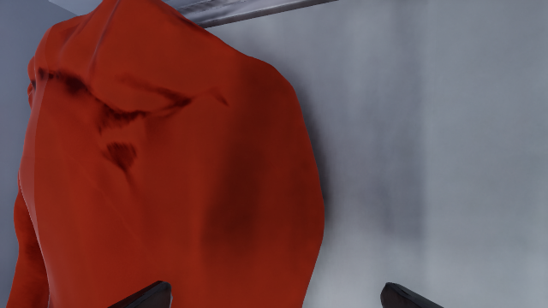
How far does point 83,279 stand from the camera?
6.01 inches

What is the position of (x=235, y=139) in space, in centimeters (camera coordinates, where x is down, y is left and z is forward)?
(-0.7, 1.9, 13.4)

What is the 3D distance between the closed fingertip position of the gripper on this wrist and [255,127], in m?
0.069

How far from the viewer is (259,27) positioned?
0.593ft

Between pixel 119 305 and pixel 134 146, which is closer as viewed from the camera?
pixel 119 305

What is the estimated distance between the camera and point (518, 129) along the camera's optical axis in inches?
4.67

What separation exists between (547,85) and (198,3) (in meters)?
0.242

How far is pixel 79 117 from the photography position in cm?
15.7

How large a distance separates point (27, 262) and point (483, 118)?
1.121ft

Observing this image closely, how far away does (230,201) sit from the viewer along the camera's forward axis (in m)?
0.133

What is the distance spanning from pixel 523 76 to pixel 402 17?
62 mm

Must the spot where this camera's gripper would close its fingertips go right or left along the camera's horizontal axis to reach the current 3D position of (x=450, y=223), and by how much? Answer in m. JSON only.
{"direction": "right", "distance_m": 0.083}

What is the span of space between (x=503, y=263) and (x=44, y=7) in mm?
456

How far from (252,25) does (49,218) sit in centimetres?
18.1

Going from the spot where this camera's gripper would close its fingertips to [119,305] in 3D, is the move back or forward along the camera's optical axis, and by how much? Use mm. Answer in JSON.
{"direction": "back", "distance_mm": 24}

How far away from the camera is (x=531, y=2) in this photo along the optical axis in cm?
12.0

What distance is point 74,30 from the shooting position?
166mm

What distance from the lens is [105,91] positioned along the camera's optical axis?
0.147 metres

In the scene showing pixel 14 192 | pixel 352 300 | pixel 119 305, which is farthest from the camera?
pixel 14 192

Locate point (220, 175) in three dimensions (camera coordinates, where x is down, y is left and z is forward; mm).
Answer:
(11, 27, 134)

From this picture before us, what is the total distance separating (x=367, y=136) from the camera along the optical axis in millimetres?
146

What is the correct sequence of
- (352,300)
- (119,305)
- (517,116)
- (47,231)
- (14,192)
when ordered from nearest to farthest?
(119,305) → (517,116) → (352,300) → (47,231) → (14,192)

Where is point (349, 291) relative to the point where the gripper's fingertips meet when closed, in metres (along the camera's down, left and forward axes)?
(0.026, -0.040, 0.040)

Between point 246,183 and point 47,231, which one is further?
point 47,231

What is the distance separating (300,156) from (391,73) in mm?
67

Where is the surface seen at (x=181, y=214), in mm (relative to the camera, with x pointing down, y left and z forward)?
(31, 47, 135)

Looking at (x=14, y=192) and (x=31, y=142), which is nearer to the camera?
(x=31, y=142)
